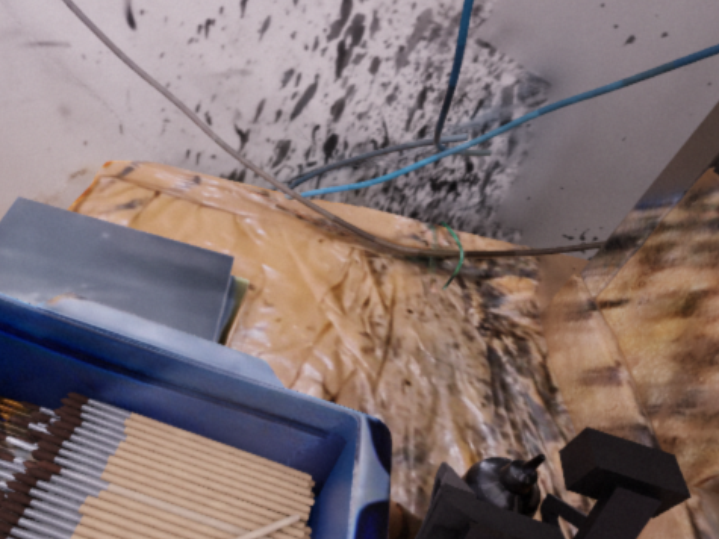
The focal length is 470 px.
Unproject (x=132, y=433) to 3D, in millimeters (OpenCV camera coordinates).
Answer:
(-175, 126, 319)

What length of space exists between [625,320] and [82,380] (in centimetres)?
53.8

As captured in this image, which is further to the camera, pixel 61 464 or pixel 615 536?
pixel 61 464

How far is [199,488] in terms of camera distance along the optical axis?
0.310 meters

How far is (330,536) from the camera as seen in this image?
0.288 meters

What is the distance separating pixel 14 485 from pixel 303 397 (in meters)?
0.201

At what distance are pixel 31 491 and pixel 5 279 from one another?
0.877ft

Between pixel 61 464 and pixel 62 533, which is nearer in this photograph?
pixel 62 533

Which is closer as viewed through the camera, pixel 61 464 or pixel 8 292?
pixel 61 464

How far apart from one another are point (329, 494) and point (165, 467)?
0.123 m

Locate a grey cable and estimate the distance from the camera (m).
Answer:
(97, 31), 0.576 m

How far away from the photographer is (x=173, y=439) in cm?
32.9

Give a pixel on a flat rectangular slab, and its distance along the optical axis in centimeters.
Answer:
(238, 295), 51.3 centimeters

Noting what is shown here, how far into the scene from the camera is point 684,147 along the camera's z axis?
0.542 meters

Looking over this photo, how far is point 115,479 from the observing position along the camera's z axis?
0.290m

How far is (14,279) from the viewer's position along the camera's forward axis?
435mm

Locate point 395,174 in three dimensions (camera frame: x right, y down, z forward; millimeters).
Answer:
(39, -124, 666)

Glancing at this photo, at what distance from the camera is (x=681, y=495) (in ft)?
0.745

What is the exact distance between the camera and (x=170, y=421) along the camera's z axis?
336 mm
